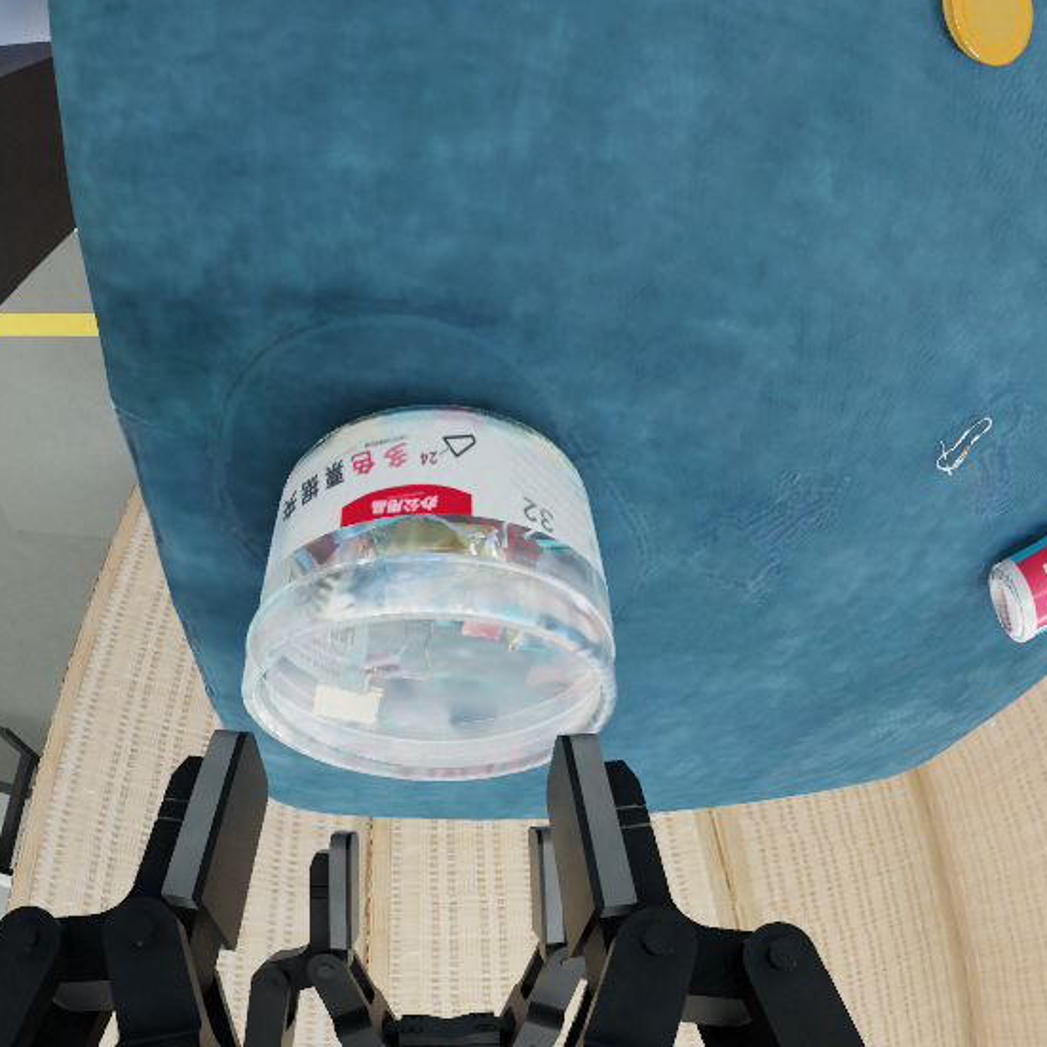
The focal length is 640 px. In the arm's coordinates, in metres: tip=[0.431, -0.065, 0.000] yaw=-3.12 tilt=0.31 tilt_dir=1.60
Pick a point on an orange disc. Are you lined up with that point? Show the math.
Orange disc: pixel (971, 35)
Spot straight below the gripper: (408, 618)
Error right in the picture ≈ 0.132 m
Error up in the picture ≈ 0.132 m
Picture right, in the arm's axes = (cos(yaw), sin(yaw)) = (cos(-3.12), sin(-3.12)) = (-1.000, -0.022)
Picture up, in the arm's axes = (-sin(yaw), cos(yaw)) = (0.022, -1.000)
Move = error right × picture right + error up × picture up = 0.132 × (-1.000, -0.022) + 0.132 × (0.022, -1.000) = (-0.129, -0.135) m
New position = tip + move = (0.431, -0.065) + (-0.129, -0.135) = (0.302, -0.200) m
Distance to move = √((-0.129)² + (-0.135)²) = 0.187 m
Lined up (within 0.02 m)? 0.187 ≥ 0.02, so no
